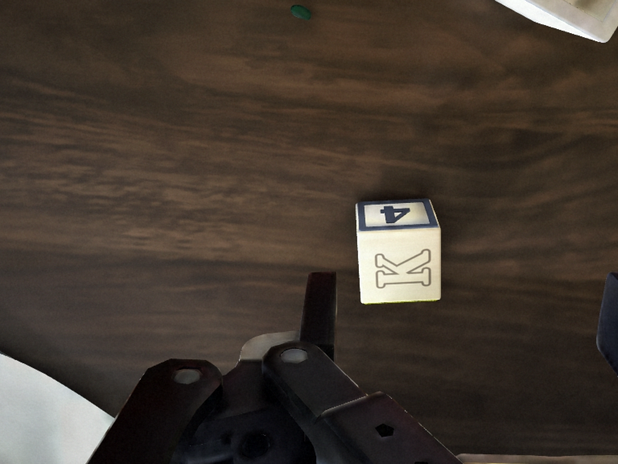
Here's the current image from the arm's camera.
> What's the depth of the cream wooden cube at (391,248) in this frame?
221 mm
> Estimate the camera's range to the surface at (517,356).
271 mm
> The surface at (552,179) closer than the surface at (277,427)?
no
